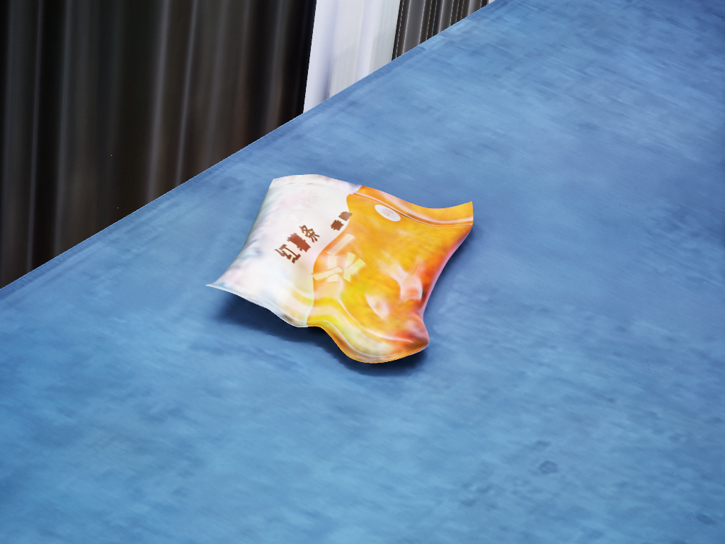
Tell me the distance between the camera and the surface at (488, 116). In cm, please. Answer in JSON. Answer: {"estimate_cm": 119.3}
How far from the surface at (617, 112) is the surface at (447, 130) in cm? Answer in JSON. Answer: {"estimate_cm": 9.5}
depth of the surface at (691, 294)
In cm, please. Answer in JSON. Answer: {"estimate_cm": 107.9}
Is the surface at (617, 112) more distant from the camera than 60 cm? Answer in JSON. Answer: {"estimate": true}
